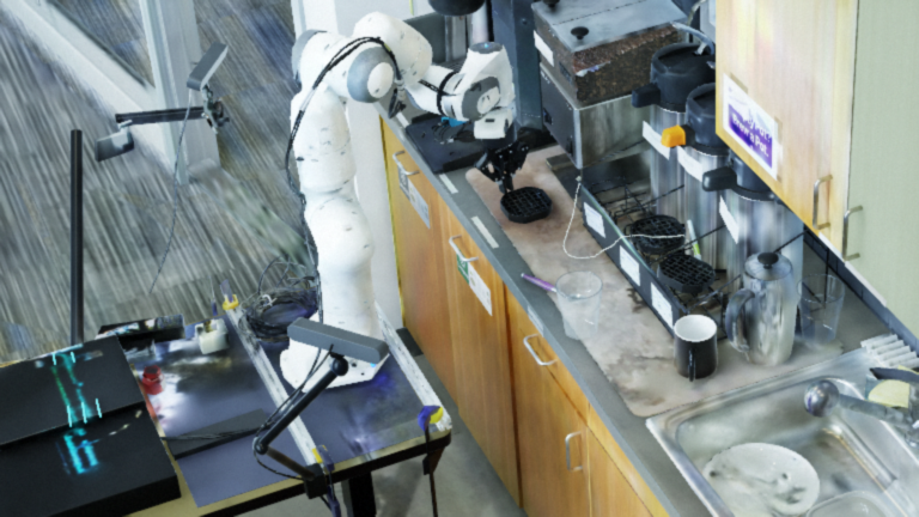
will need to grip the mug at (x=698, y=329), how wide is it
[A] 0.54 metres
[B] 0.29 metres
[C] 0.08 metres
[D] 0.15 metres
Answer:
[C] 0.08 metres
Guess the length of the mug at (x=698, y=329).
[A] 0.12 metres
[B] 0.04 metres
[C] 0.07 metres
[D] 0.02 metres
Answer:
[A] 0.12 metres
